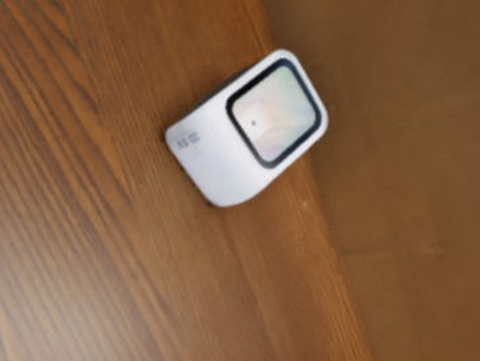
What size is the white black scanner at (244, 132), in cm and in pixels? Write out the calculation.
Real size: about 13.9 cm
Edge pixels: (189, 175), (311, 83)
Size in pixels = sqrt((311 - 189)^2 + (175 - 83)^2) = 153 px
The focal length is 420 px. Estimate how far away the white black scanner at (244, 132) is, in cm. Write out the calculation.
Distance = focal length * real size / size in pixels = 420 * 13.9 / 153 = 38.2 cm
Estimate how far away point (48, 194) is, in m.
0.312
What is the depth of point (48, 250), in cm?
30.7
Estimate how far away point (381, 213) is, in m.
0.470
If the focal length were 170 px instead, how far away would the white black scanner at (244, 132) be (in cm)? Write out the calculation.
Distance = focal length * real size / size in pixels = 170 * 13.9 / 153 = 15.4 cm
